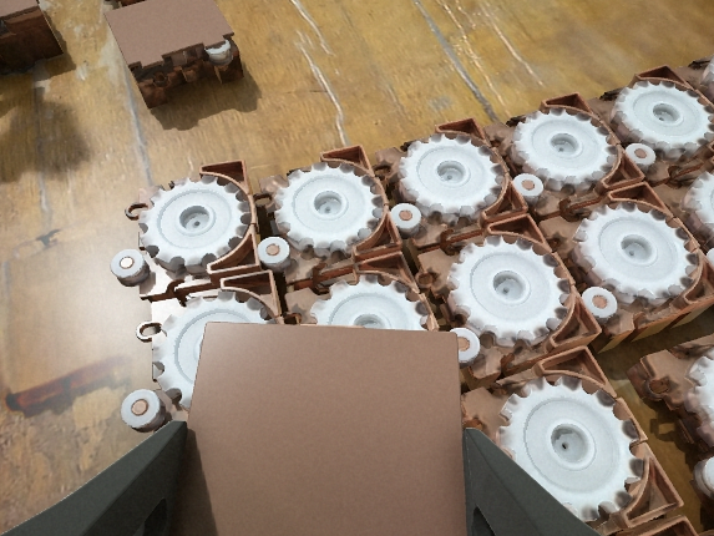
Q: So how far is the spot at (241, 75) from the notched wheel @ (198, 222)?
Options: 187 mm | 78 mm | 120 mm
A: 120 mm
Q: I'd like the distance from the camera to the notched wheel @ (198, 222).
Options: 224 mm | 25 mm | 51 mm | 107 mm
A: 224 mm
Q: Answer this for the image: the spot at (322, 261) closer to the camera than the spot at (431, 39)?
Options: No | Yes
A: Yes
